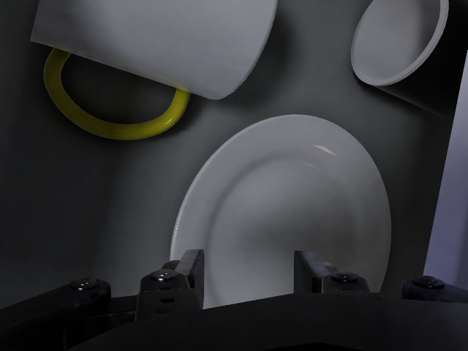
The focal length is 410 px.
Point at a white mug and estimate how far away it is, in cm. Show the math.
Location: (176, 44)
Opposite edges: (43, 69), (252, 69)
Apparent size = 252 - 43 = 209 px
Actual size ≈ 10.3 cm
Distance = focal length × actual size / apparent size = 410 × 10.3 / 209 = 20.2 cm
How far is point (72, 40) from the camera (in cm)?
17.9
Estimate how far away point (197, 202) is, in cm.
25.1
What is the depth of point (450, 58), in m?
0.27
